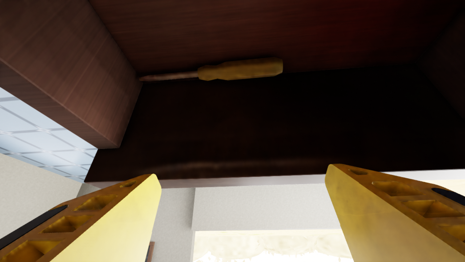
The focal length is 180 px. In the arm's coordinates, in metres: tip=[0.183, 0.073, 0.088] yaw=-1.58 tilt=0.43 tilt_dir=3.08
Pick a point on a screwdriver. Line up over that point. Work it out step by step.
Screwdriver: pixel (227, 70)
Going straight down, the gripper lands at: (236, 43)
Gap right in the picture ~ -0.010 m
Gap up in the picture ~ -0.017 m
Picture right, in the arm's axes = (cos(yaw), sin(yaw)) = (cos(-1.58), sin(-1.58)) = (-0.009, -1.000)
Picture up, in the arm's axes = (-sin(yaw), cos(yaw)) = (1.000, -0.009)
Move = gap right * picture right + gap up * picture up = -0.010 * (-0.009, -1.000) + (-0.017) * (1.000, -0.009) = (-0.017, 0.010) m
Target = tip + move = (0.183, 0.073) + (-0.017, 0.010) = (0.166, 0.083) m
Length of the move = sqrt((-0.017)**2 + 0.010**2) = 0.01972 m
Already lined up (within 0.02 m)? 0.01972 < 0.02, so yes
